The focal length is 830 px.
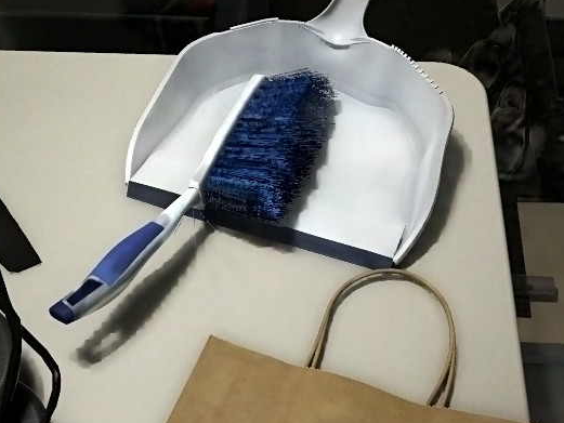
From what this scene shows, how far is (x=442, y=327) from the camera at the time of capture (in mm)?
606

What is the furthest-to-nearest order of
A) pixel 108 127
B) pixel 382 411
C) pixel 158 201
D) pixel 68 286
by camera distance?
pixel 108 127 → pixel 158 201 → pixel 68 286 → pixel 382 411

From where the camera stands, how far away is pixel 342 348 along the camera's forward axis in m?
0.596

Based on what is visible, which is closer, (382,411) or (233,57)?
(382,411)

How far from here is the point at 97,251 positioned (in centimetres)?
66.0

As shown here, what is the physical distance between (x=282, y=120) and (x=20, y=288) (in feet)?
0.799

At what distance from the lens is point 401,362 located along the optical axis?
588 mm

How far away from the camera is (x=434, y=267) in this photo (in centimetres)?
64.1

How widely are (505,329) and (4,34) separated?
3.939 feet

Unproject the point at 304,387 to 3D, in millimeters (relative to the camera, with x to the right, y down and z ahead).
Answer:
(15, 120, 566)

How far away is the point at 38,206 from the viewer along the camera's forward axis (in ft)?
2.273

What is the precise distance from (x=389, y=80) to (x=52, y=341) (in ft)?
1.180

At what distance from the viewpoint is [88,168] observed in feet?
2.360

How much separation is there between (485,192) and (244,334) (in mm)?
239

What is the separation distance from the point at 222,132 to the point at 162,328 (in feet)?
0.542

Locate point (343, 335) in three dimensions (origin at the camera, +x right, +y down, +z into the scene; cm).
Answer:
(4.5, 9.0, 60.3)

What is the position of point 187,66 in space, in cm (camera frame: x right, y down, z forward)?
(-8.3, -12.9, 74.4)

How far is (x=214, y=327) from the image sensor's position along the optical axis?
2.006 feet

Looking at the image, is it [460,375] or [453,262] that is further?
[453,262]

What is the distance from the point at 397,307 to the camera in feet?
2.027

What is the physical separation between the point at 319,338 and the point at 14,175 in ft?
1.006

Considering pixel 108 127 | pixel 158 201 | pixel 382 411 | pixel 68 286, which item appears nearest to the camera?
pixel 382 411

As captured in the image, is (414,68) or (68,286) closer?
(68,286)
